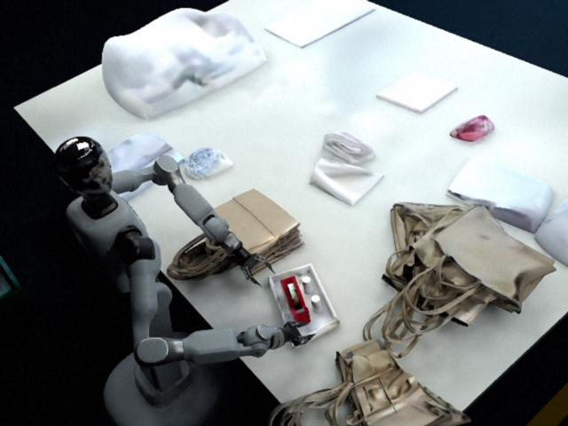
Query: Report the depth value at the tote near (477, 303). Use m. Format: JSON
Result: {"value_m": 2.28}
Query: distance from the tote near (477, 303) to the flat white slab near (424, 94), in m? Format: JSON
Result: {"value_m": 1.48}
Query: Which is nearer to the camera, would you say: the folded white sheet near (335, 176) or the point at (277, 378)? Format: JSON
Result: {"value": "point at (277, 378)"}
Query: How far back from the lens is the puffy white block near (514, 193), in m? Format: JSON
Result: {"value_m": 2.75}
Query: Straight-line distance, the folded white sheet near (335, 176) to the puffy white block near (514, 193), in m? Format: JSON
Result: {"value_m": 0.81}
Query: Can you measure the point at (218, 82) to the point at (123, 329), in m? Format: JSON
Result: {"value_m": 1.54}
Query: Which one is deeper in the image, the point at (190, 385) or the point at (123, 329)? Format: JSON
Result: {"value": "point at (123, 329)"}
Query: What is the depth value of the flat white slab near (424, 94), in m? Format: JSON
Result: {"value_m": 3.40}
